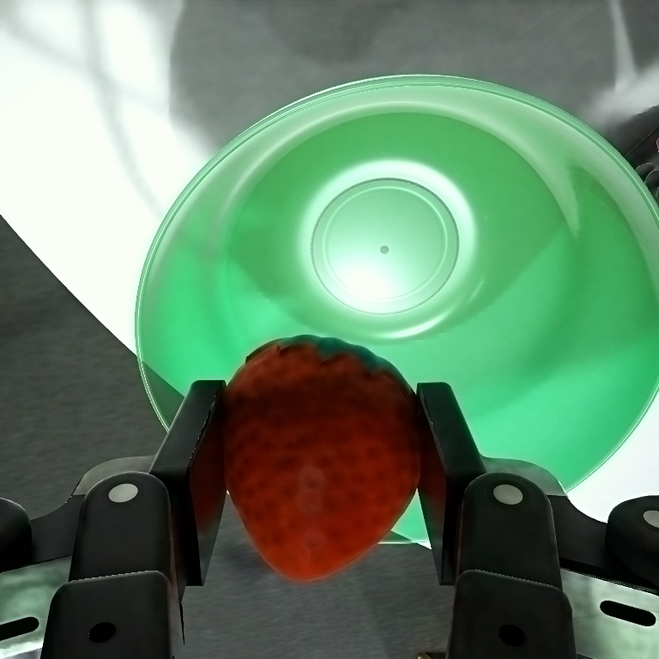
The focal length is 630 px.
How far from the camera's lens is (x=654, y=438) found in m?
0.297

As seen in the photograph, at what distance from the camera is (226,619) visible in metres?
1.556

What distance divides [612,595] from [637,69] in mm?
196

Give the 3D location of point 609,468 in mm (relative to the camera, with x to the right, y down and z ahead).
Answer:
(138, 69, 307)

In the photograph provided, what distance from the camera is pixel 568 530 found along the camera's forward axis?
0.292 feet

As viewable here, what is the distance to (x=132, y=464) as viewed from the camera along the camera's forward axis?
10.5 cm

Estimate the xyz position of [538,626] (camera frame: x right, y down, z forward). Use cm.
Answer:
(2.0, 2.9, 6.1)

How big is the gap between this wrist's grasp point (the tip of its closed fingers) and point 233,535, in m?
1.358

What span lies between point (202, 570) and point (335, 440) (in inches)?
1.21

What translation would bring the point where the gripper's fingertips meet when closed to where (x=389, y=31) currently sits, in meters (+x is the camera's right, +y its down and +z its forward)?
(0.022, -0.121, 0.076)

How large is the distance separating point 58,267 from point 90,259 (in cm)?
1.4

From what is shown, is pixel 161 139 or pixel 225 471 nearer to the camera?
pixel 225 471

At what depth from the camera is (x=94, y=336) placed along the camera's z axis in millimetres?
1148

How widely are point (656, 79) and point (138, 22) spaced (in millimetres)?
180

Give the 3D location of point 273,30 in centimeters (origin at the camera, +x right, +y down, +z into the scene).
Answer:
(-1.9, -10.2, 21.3)

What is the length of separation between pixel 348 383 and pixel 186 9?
6.30 inches

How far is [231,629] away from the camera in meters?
1.575

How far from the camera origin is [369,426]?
112 mm

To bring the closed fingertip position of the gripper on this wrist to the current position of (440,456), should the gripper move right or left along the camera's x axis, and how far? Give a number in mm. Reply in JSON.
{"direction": "right", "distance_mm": 20}

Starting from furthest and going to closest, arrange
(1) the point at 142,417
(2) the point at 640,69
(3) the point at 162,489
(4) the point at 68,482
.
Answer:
(4) the point at 68,482
(1) the point at 142,417
(2) the point at 640,69
(3) the point at 162,489

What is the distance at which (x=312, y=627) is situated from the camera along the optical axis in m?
1.564

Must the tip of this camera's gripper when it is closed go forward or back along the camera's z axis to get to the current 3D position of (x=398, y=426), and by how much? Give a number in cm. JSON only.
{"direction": "back", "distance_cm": 1.9}

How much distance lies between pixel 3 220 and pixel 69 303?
0.172m

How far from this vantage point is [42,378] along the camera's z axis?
1.198 metres

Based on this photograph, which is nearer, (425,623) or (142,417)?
(142,417)

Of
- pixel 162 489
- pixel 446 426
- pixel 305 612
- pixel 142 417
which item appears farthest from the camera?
pixel 305 612

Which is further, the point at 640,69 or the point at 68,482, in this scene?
the point at 68,482
